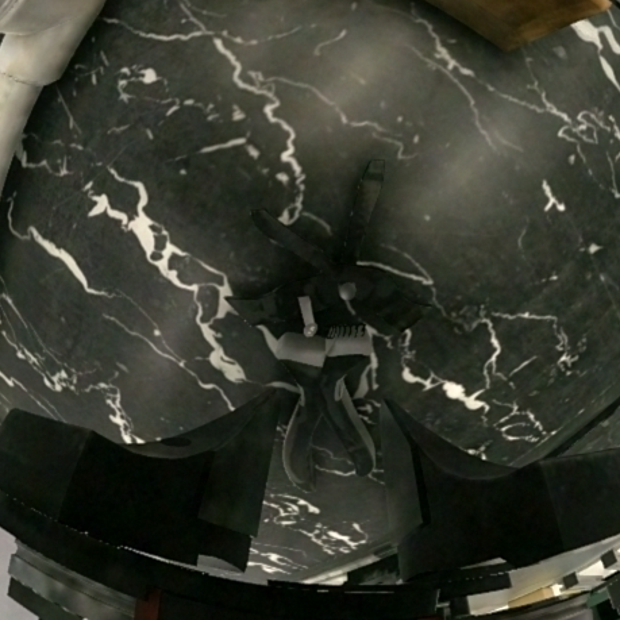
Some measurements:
Q: distance between point 101,318 and the pliers at 346,347? Roughly is fine.
0.12 metres
How far apart, point to point, are point 191,326 and point 331,436? Roughly is fine.
0.09 metres
Please determine whether point 331,436 is closer to the camera than point 519,118. Answer yes or no.
No
Under 0.08 metres from the camera, point 191,326? Answer yes or no.
No
How far would I have to move to get from point 539,412 to point 192,43 in a straight line? Roughly is fine.
0.25 metres
